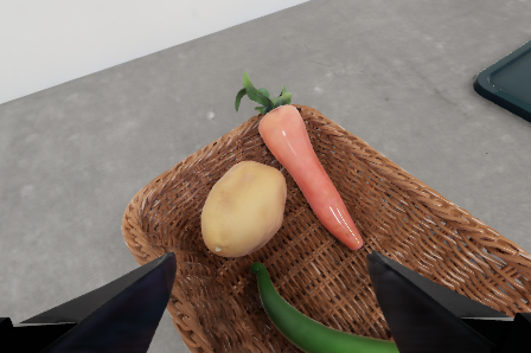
The estimated width of the potato is 6 cm.
Between the green chili pepper at (320, 340) and the potato at (257, 192), the distance is 11 cm.
